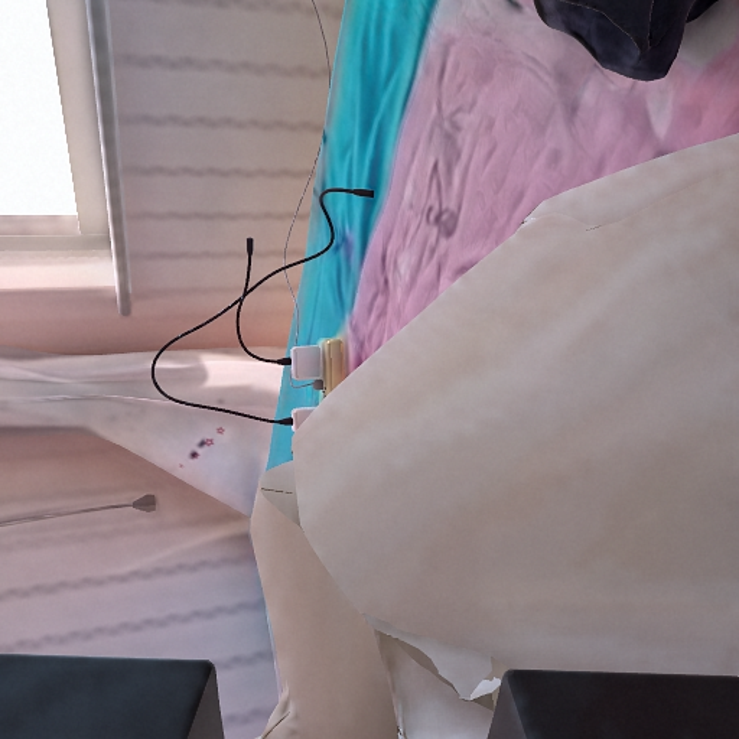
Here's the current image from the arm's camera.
[request] Judging by depth only, is the white charger at (292, 422) nearer to the viewer than the spot at pixel (562, 325)?
[reply] No
[request] What's the camera depth reading for the spot at pixel (572, 471)? Reply in plain English.
[reply] 10.4 centimeters, roughly.
[request] How long would a straight line from the white charger at (292, 422) to the spot at pixel (572, 471) be? Reply in plain English.
[reply] My estimate is 85.0 centimeters.
[request] Along the viewing direction, how far away is the spot at pixel (111, 387)? Reply in plain English.
[reply] Roughly 165.6 centimeters.
[request] What's the distance from my viewpoint to the spot at pixel (523, 461)? Reply in plain English.
[reply] The depth is 10.7 centimeters.
[request] Report the depth value at the spot at pixel (706, 653). Reply in plain English.
[reply] Estimated at 8.8 centimeters.
